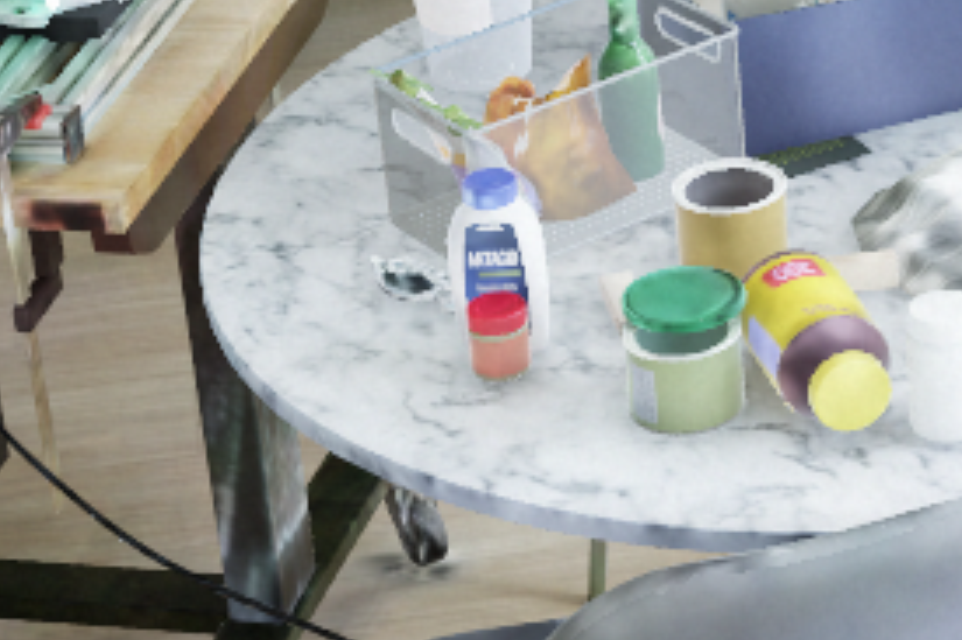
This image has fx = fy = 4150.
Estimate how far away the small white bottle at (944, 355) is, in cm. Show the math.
Actual size ~ 10.3 cm
Endpoints: (941, 290), (950, 439)
Size in the image = sqrt((950 - 941)**2 + (439 - 290)**2) = 149 px
Distance = focal length * actual size / size in the image = 4150 * 10.3 / 149 = 286.9 cm
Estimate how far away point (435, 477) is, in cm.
291.0
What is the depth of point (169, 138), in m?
3.51
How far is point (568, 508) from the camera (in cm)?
285.0
